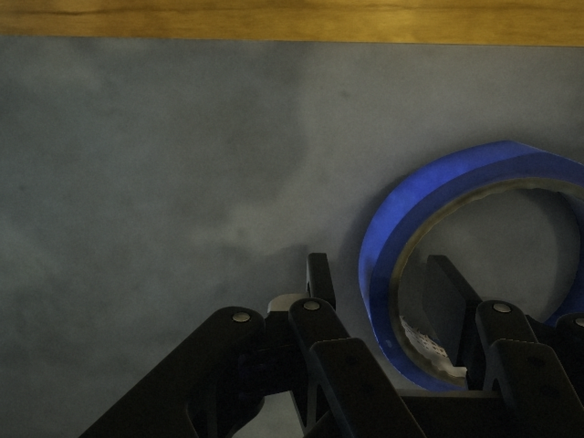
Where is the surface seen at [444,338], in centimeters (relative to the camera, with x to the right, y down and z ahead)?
(4.8, 3.8, 14.7)

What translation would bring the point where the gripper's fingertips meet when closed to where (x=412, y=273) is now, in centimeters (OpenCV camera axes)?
(1.7, 0.0, 1.3)

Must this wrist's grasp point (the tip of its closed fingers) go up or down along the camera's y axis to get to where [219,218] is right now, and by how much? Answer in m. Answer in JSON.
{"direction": "up", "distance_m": 0.021}

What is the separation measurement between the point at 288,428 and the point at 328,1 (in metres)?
0.796

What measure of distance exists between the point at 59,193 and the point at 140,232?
0.032 meters

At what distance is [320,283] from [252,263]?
0.048 m

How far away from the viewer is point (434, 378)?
0.558 ft

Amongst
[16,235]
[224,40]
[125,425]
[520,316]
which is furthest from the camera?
[16,235]

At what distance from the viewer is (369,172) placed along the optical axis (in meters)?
0.170

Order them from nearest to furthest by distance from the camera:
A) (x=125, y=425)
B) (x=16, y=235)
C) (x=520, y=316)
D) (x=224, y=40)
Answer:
(x=125, y=425) → (x=520, y=316) → (x=224, y=40) → (x=16, y=235)

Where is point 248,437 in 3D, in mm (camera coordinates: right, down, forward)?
(-19, 98, 210)

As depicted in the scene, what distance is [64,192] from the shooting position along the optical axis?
0.568 feet

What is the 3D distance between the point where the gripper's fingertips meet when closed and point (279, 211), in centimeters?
4.3

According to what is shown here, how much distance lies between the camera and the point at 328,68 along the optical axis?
6.23 inches

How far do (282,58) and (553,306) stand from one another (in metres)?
0.143

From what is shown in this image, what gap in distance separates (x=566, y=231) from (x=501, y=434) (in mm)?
118

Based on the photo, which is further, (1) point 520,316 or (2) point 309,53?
(2) point 309,53

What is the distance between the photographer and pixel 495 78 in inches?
6.25

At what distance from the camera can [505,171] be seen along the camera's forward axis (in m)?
0.145

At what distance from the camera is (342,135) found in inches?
6.52

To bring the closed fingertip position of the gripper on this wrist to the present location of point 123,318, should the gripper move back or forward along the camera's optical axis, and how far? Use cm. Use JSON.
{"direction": "forward", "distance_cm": 2.1}

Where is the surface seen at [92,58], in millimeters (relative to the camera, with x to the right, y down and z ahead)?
(-67, -54, 158)

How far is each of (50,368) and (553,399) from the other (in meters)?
0.191

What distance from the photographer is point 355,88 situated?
0.160 meters

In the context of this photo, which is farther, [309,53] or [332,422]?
[309,53]

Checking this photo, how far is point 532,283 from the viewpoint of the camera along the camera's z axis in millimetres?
184

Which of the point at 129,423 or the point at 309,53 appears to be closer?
the point at 129,423
